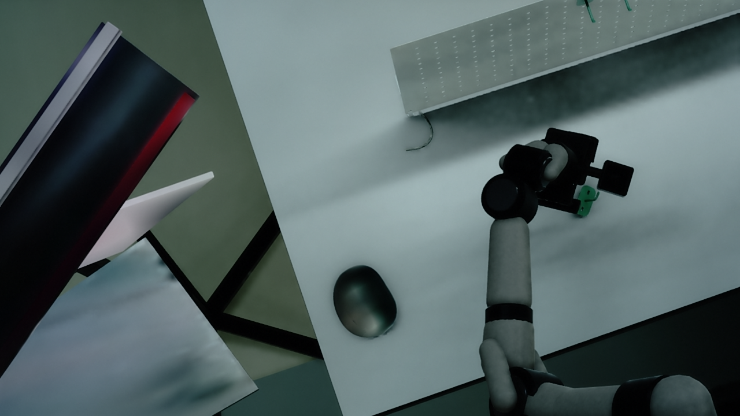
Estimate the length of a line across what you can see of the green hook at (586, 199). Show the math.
Actual span ≈ 4.4 cm
Opposite edges: (579, 214), (592, 187)
Span in the image = sqrt((592 - 579)^2 + (214 - 187)^2) = 30 px
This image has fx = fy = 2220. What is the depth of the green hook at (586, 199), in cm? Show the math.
Distance from the camera = focal length * actual span / span in the image = 2220 * 4.4 / 30 = 325.6 cm
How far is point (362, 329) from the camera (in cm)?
321.1
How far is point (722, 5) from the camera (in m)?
3.23
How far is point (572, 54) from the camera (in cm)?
323.5
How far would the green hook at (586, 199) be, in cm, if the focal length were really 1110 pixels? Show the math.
Distance from the camera = focal length * actual span / span in the image = 1110 * 4.4 / 30 = 162.8 cm
